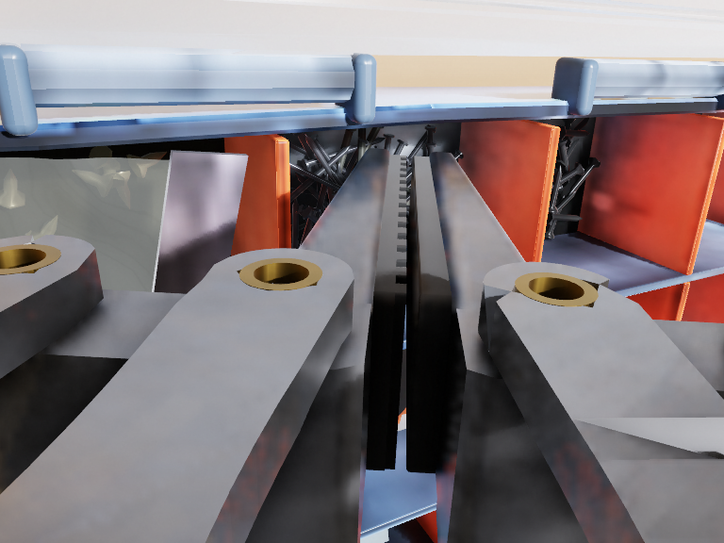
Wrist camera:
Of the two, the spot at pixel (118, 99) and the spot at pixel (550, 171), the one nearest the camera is the spot at pixel (118, 99).
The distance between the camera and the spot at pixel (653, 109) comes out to 13.4 centimeters.
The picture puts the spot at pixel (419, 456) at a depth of 6.1 centimeters.
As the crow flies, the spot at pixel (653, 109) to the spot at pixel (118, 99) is 11.1 centimeters.
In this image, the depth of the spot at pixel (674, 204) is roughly 16.4 centimeters.
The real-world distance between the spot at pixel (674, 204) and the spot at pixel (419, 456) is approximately 13.6 centimeters.
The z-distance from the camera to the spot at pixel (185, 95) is 8.8 centimeters.
